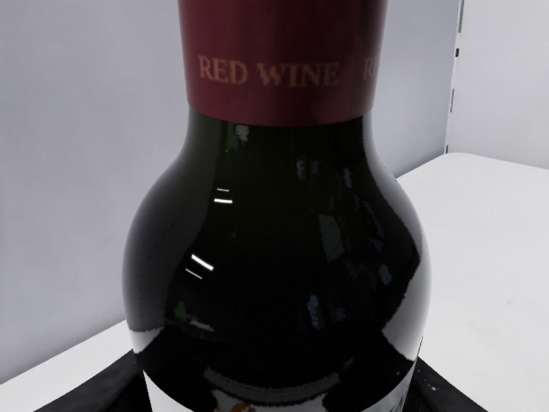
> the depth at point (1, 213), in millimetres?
274
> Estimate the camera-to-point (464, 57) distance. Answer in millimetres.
568
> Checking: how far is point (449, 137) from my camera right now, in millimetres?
627
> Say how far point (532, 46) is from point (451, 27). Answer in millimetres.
106
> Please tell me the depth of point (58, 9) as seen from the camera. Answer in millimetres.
258
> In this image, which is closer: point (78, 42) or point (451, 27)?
point (78, 42)
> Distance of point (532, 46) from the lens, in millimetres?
505
